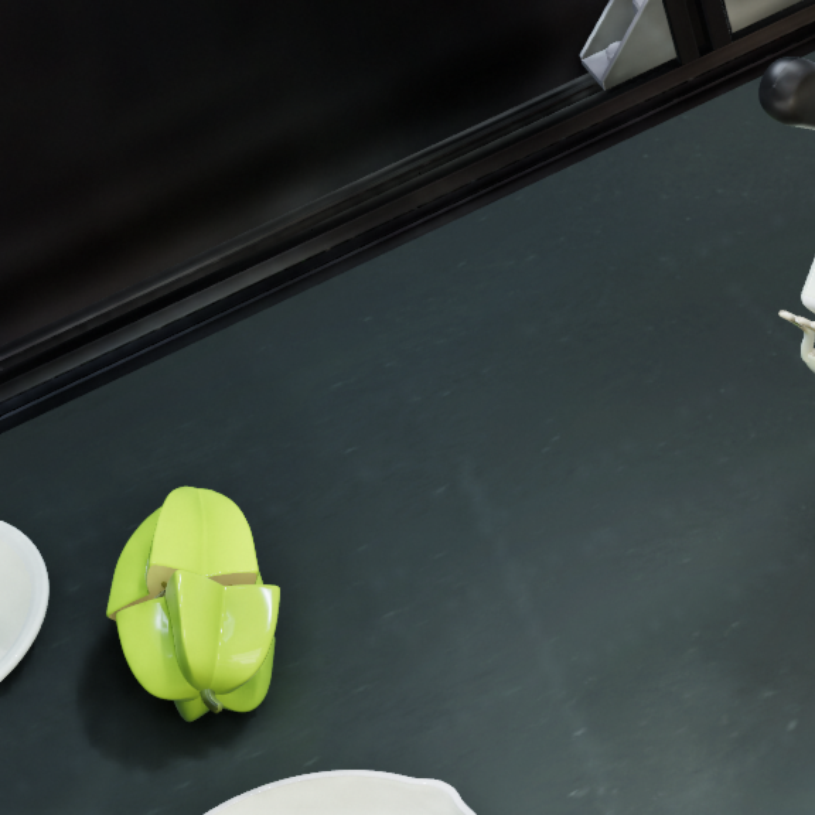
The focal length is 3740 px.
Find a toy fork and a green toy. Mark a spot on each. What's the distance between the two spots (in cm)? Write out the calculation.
Toy fork: at (812, 357), depth ≈ 106.8 cm
Green toy: at (200, 645), depth ≈ 110.4 cm
Difference in the image plane ≈ 19.9 cm
Depth difference = 110.4 - 106.8 = 3.6 cm
Distance = √(difference in the image plane² + depth difference²) = √(19.9² + 3.6²) = 20.2 cm
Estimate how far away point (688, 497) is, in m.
1.158
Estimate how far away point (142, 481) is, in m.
1.218
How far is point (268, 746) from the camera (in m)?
1.116
